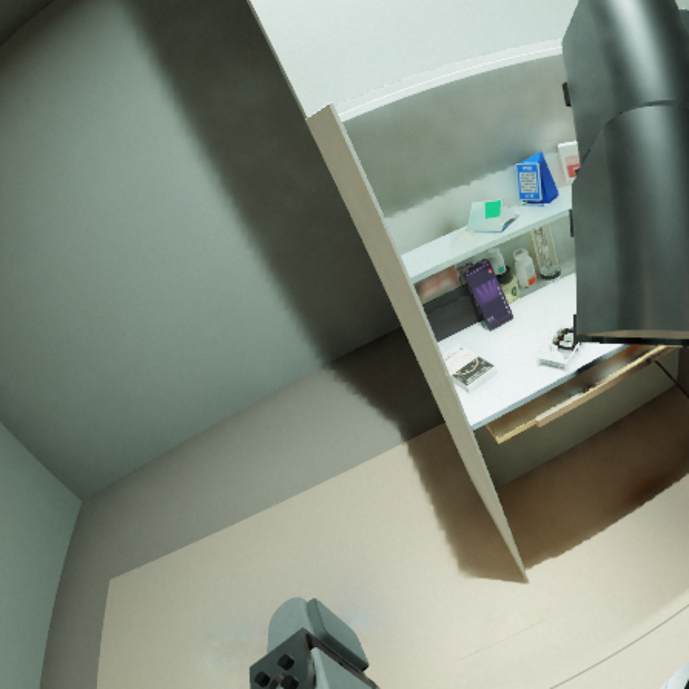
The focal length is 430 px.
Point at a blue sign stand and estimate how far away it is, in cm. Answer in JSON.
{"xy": [531, 173], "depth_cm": 93.0}
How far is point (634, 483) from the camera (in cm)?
142.5
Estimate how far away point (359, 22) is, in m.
0.687
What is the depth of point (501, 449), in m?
1.531
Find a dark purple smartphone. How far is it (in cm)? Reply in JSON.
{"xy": [486, 295], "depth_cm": 98.1}
